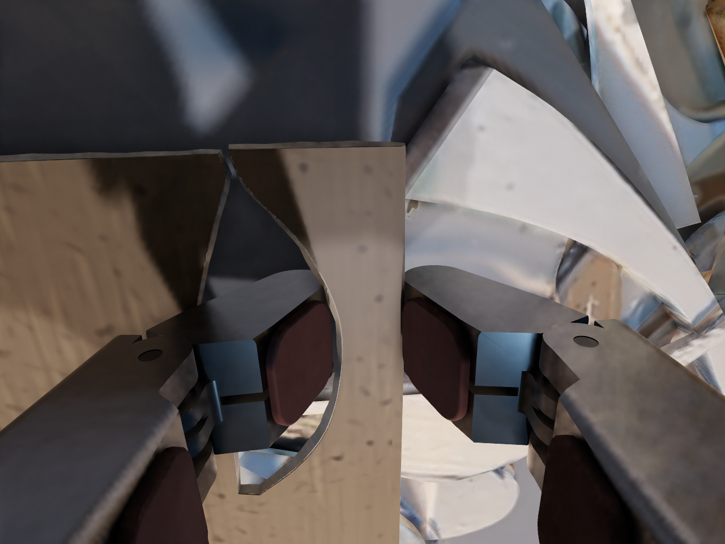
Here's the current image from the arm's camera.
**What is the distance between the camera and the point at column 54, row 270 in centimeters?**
approximately 11.8 cm

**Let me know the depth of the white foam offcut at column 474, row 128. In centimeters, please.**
approximately 16.8 cm

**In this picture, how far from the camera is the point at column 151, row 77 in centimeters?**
approximately 14.2 cm

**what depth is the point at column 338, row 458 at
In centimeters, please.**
approximately 15.5 cm

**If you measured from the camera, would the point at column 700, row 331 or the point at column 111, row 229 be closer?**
the point at column 111, row 229

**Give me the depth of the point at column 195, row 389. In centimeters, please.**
approximately 10.3 cm

